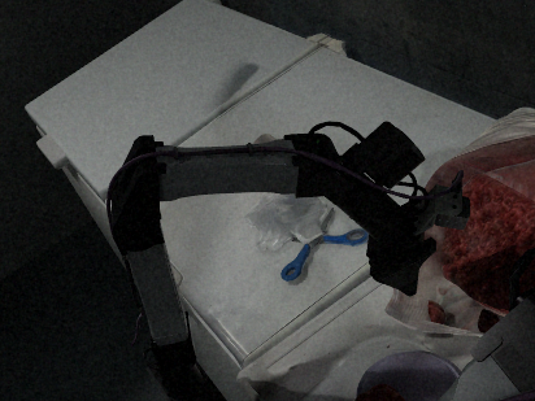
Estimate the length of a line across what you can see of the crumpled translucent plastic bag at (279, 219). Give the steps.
Real size ≈ 16.5 cm
Edge pixels: (250, 226), (327, 208)
Size in the image = sqrt((327 - 250)^2 + (226 - 208)^2) = 79 px
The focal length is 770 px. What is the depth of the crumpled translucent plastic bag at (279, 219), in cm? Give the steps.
Distance from the camera = focal length * real size / size in the image = 770 * 16.5 / 79 = 160.8 cm
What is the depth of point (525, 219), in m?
1.091
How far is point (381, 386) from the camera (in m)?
1.080
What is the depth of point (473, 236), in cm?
116.0
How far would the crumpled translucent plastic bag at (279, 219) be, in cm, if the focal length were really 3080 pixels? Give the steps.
Distance from the camera = focal length * real size / size in the image = 3080 * 16.5 / 79 = 643.3 cm
